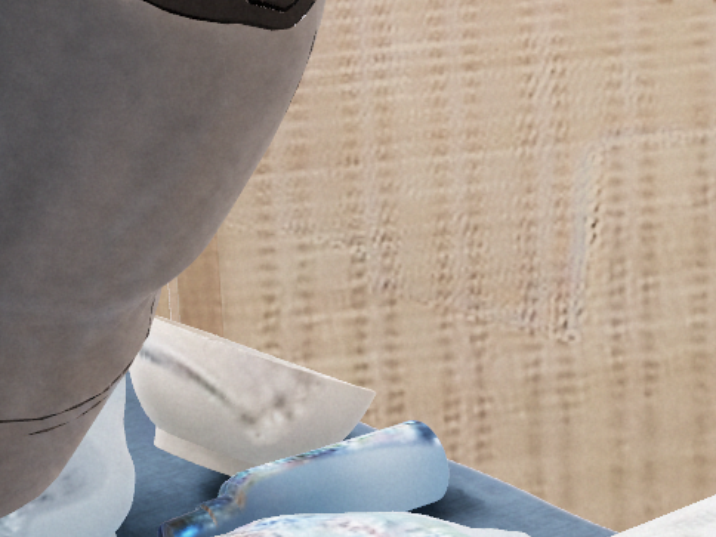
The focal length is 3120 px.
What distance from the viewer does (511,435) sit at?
2.246 meters

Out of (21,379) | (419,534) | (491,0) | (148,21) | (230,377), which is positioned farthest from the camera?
(491,0)

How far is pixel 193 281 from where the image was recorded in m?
2.169

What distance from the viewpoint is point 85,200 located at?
1.913 ft

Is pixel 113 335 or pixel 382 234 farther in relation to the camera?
pixel 382 234

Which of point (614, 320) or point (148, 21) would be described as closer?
point (148, 21)

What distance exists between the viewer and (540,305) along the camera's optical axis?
2221 mm

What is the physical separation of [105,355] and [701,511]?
0.514 meters

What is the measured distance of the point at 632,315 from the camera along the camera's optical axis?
2235 mm

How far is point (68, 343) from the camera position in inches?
24.87

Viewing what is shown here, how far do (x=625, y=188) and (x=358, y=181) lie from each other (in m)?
0.192

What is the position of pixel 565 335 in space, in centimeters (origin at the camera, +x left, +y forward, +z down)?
(-14.9, 223.0, 4.8)

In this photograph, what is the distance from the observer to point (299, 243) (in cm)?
217.6

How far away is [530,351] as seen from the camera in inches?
87.78

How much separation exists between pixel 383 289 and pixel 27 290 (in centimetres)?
159.5

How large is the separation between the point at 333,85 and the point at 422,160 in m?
0.085

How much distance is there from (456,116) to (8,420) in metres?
1.538

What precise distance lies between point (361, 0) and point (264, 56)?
5.138ft

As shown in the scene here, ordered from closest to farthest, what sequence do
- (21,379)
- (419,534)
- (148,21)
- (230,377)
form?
(148,21), (21,379), (419,534), (230,377)

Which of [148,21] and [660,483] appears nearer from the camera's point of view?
[148,21]

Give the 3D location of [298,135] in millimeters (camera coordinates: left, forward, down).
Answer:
(41, 2152, -92)

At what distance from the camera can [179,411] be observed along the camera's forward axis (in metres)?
1.324

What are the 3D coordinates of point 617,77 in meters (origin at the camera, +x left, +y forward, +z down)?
(-0.182, 2.182, -0.134)
